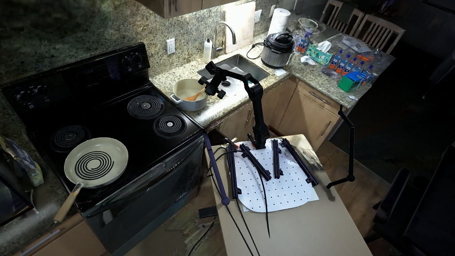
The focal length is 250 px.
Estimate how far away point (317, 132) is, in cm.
234.4
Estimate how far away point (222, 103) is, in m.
1.775
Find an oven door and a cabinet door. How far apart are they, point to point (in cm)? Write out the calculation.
Oven door: at (144, 191), depth ≈ 139.8 cm
Cabinet door: at (313, 122), depth ≈ 232.5 cm
Offset across the image ≈ 135.3 cm
Depth offset = 232.5 - 139.8 = 92.7 cm
Distance = √(offset across the image² + depth offset²) = √(135.3² + 92.7²) = 164.0 cm
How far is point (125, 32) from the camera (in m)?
1.483
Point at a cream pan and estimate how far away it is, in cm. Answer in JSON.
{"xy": [115, 148], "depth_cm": 131.3}
